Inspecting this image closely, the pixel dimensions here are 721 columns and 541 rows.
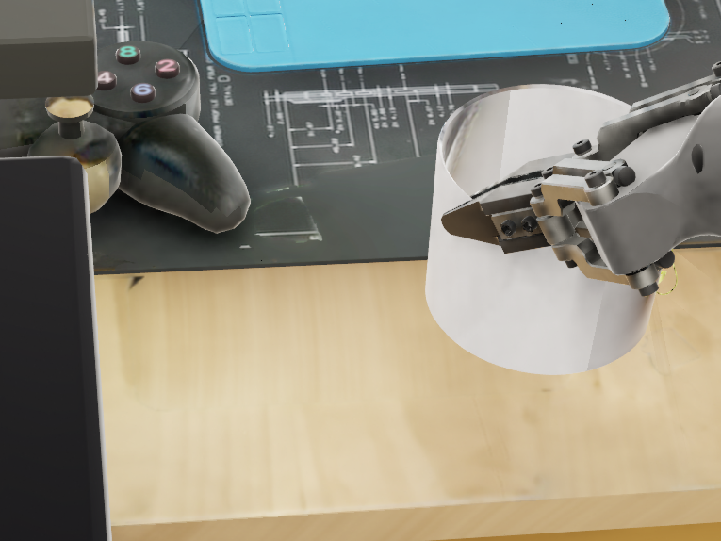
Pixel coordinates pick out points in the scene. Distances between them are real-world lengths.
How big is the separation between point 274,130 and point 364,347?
138 millimetres

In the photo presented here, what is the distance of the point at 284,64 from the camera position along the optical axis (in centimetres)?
137.7

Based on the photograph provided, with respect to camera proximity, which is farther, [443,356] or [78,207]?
[443,356]

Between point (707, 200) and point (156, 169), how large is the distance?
0.314 meters

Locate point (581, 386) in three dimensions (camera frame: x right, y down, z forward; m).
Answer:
(0.084, 0.044, 1.232)

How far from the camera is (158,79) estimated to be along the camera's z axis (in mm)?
1294

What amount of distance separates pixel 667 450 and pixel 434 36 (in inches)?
10.50

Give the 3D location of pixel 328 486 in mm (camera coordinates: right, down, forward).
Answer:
(-12, 79, 1186)

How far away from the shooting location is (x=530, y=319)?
1.142 metres

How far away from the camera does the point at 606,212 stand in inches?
40.34

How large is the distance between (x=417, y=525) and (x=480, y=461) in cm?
3.5

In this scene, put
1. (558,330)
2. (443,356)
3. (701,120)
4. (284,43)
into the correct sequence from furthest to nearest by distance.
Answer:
(284,43) → (443,356) → (558,330) → (701,120)

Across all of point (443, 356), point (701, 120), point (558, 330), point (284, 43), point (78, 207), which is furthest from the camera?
point (284, 43)

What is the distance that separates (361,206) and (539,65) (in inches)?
4.95

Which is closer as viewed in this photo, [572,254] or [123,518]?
[572,254]

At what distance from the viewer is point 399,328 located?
1.255 m

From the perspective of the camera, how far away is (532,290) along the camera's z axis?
113.4 cm

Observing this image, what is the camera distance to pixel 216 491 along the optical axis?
3.880 ft

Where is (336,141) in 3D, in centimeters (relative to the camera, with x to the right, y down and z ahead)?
(-1.0, -5.3, 134.2)

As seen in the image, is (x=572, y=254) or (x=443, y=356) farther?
(x=443, y=356)

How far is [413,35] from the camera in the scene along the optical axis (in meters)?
1.397

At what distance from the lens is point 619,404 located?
122.5cm

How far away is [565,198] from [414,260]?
24.1 centimetres
